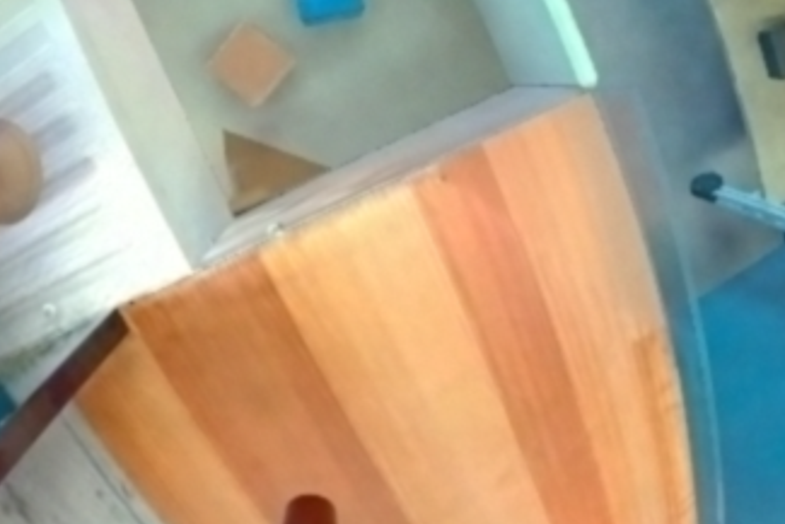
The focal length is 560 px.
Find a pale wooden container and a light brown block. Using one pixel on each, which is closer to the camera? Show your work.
Pale wooden container: at (8, 175), depth ~ 18.8 cm
Light brown block: at (245, 68), depth ~ 25.0 cm
Compare the depths: 18.8 < 25.0
Answer: pale wooden container
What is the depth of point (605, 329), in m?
0.209
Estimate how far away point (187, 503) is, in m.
0.231
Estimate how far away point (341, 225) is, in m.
0.202
